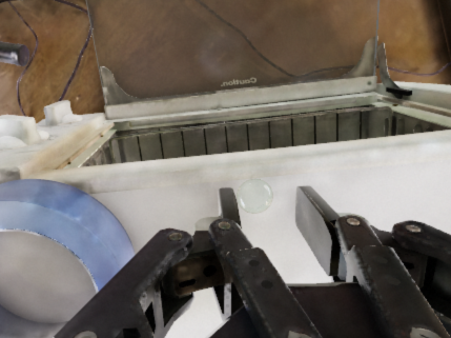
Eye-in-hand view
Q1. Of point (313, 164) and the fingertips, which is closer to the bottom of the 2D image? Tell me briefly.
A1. The fingertips are closer to the bottom edge than point (313, 164).

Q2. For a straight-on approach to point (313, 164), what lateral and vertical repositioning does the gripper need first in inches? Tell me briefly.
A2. Move 1.1 inches to the right and 0.7 inches up.

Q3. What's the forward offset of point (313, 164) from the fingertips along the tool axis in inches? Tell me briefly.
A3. Approx. 0.4 inches.

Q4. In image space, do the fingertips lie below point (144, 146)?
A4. Yes.

